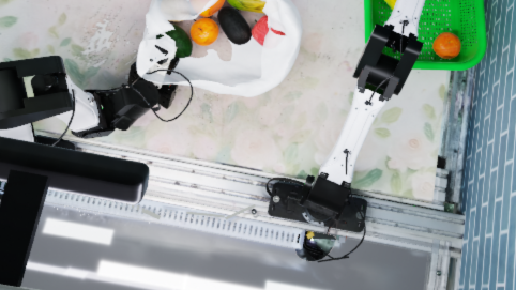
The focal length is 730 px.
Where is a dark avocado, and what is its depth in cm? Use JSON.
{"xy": [230, 24], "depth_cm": 156.8}
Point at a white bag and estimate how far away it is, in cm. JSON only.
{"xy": [271, 69], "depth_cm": 144.3}
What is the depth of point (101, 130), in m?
1.365
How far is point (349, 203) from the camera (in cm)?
151.4
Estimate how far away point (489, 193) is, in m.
1.398
